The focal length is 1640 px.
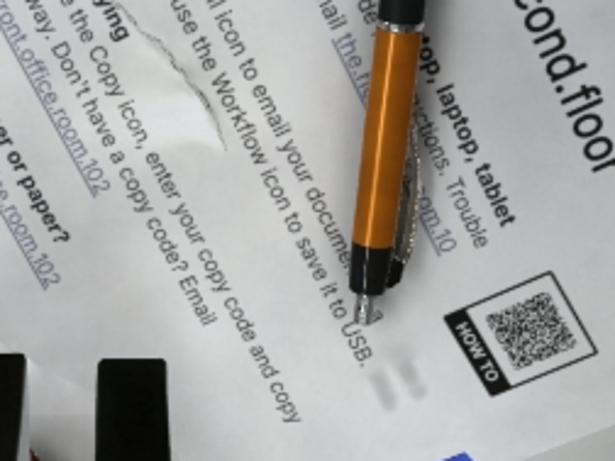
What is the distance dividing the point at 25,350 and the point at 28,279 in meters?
0.022

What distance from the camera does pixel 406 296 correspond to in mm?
465

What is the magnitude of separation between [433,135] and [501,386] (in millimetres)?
78

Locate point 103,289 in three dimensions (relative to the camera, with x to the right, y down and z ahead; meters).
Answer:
(-0.058, 0.017, 0.466)

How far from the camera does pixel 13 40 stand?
440 millimetres

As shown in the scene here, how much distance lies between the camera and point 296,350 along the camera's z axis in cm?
47.1

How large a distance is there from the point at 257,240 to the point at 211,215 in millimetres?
15

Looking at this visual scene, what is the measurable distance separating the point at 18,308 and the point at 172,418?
2.20 inches

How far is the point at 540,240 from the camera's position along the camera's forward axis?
1.502 feet

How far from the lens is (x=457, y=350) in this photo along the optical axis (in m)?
0.470

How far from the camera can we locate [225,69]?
0.442m

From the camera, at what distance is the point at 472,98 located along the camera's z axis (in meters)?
0.444

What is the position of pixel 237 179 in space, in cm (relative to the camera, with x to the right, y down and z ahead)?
(-1.9, -1.4, 45.3)

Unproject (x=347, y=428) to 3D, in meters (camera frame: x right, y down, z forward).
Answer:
(0.012, 0.058, 0.480)

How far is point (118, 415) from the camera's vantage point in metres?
0.160

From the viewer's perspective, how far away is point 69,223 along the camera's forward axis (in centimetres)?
45.9

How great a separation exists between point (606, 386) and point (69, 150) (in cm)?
16.5

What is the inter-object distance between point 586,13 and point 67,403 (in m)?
0.184
